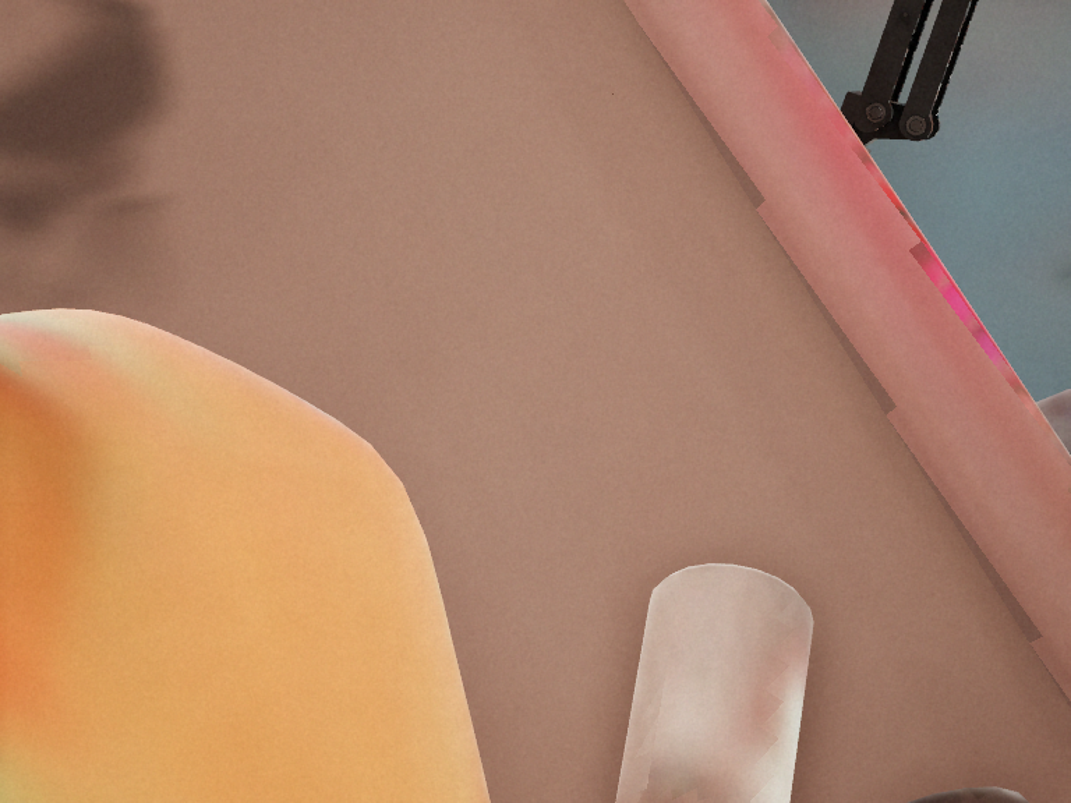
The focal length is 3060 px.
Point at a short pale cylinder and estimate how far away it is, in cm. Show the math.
Location: (737, 735)
Edge pixels: (637, 678), (803, 700)
Size in pixels = √((803 - 637)² + (700 - 678)²) = 167 px
Actual size ≈ 2.4 cm
Distance = focal length × actual size / size in pixels = 3060 × 2.4 / 167 = 44.0 cm
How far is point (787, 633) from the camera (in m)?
0.43
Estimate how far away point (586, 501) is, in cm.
47.3
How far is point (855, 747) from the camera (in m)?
0.45
